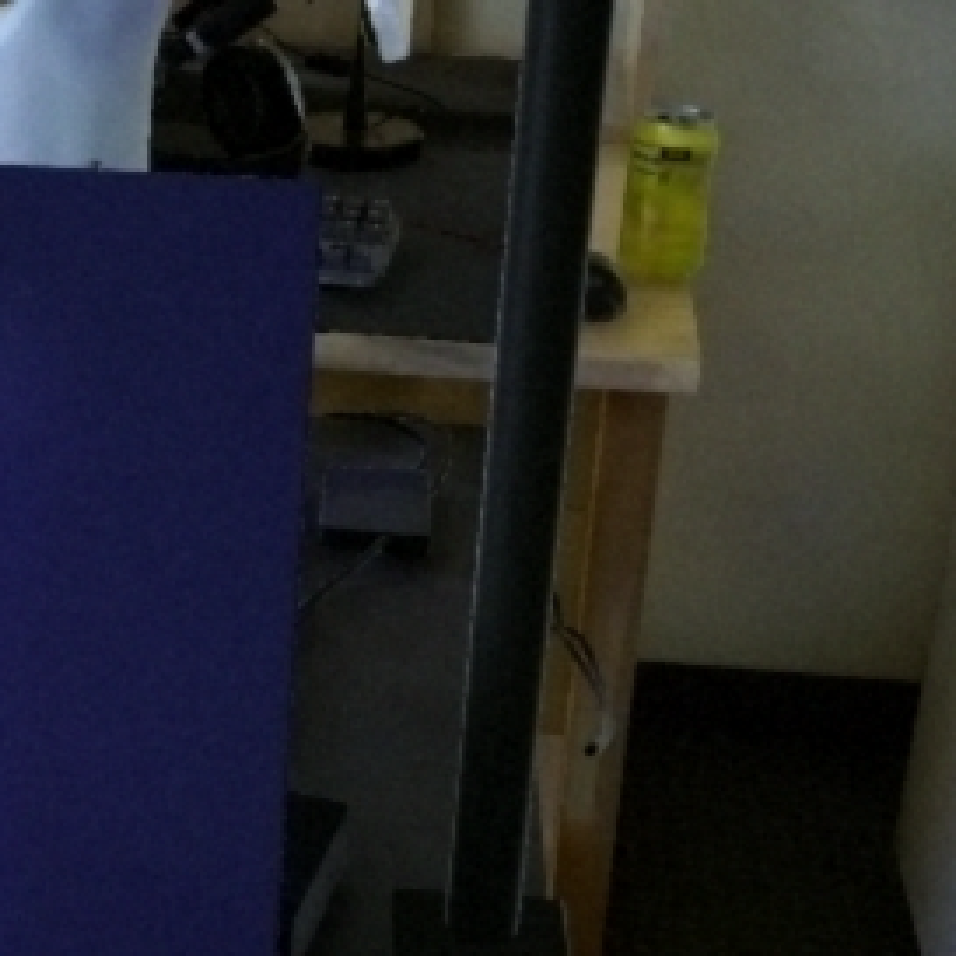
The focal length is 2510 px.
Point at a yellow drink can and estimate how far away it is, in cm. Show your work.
Location: (674, 194)
Edge pixels: (657, 279), (678, 105)
Apparent size = √((678 − 657)² + (279 − 105)²) = 175 px
Real size ≈ 13.6 cm
Distance = focal length × real size / apparent size = 2510 × 13.6 / 175 = 195.1 cm
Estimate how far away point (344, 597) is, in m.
1.473
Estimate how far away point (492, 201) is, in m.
2.102
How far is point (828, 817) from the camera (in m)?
2.721
